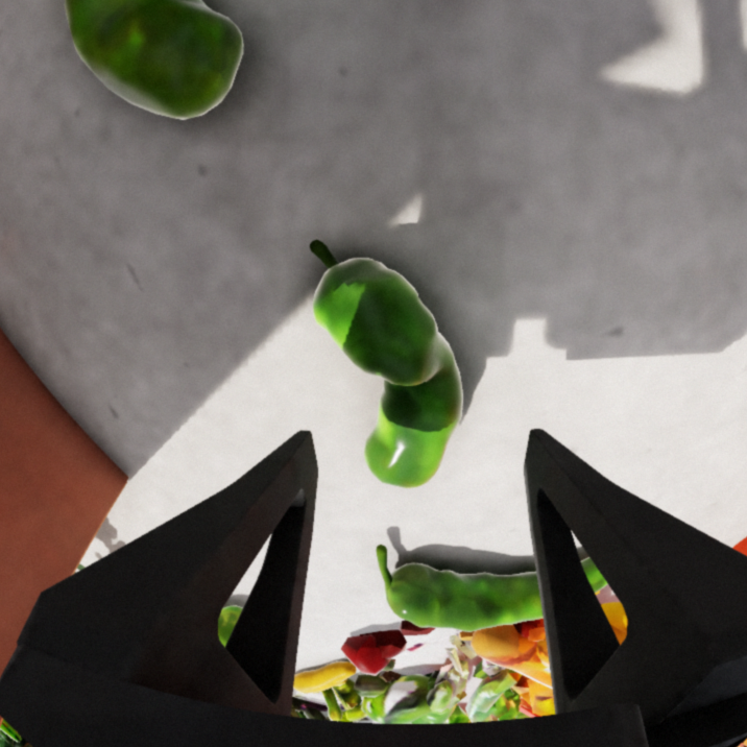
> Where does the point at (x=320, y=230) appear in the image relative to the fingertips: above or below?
Above
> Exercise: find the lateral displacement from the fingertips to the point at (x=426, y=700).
Right: 4 mm
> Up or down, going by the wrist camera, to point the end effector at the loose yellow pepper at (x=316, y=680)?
Down
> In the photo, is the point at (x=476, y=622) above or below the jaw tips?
Below
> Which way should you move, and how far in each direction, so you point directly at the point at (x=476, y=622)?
Right: 23 mm, down: 105 mm
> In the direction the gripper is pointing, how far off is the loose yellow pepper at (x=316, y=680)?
20 mm
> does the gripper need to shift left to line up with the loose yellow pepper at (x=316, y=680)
Yep
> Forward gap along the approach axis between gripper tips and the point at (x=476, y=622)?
5 mm
